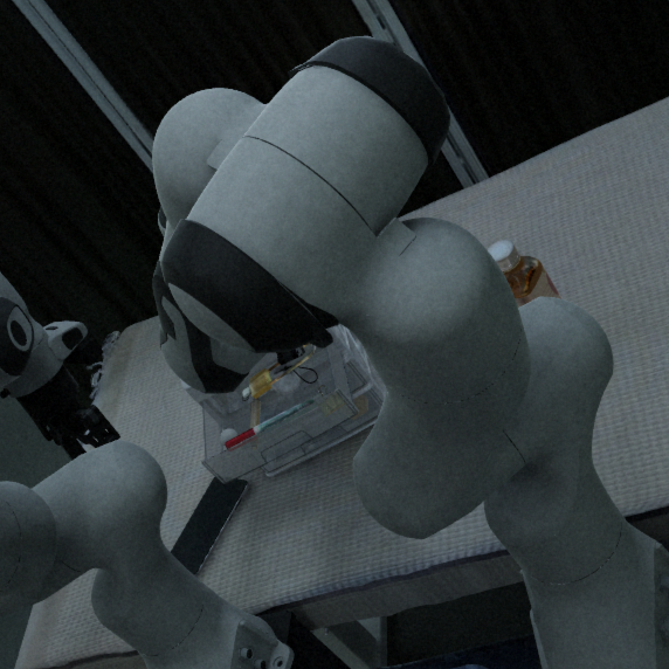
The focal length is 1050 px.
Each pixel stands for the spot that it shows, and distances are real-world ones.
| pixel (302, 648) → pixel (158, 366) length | 70 centimetres |
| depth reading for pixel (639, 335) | 135 centimetres |
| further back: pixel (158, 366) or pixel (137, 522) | pixel (158, 366) |
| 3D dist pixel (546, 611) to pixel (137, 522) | 43 centimetres |
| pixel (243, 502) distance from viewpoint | 154 centimetres |
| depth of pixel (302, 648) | 136 centimetres |
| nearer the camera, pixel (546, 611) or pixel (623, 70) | pixel (546, 611) |
